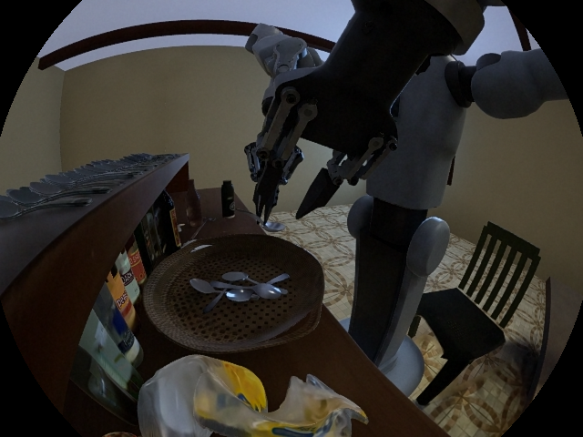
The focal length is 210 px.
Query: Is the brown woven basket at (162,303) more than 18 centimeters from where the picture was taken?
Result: yes
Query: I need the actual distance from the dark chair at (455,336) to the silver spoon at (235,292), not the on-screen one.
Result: 95.8 centimeters
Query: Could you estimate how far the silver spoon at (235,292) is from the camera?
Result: 48.2 centimeters
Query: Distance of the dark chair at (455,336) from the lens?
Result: 63.0 centimeters
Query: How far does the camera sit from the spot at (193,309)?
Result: 43.2 centimeters
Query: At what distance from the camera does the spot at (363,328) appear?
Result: 64.4 centimeters
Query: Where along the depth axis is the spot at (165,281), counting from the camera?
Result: 48.1 centimeters
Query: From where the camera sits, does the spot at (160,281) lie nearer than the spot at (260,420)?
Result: no
